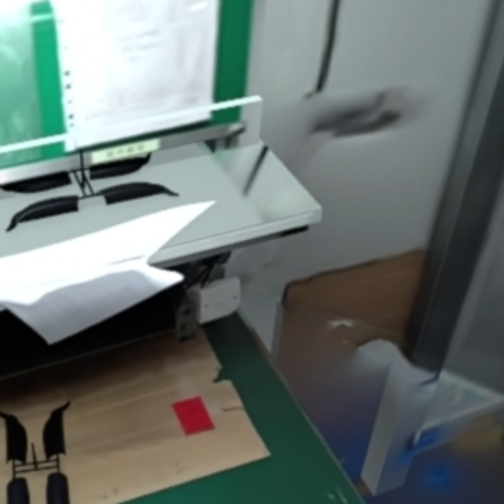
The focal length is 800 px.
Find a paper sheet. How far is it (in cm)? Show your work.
Pixel: (71, 284)
Endpoints: (91, 234), (114, 313)
Size in pixels = sqrt((114 - 91)^2 + (313 - 234)^2) = 82 px
Physical size ≈ 11.5 cm
Distance from the camera = focal length * physical size / size in pixels = 800 * 11.5 / 82 = 112.2 cm
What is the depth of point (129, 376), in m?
1.428
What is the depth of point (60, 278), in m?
1.046
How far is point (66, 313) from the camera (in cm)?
106.7
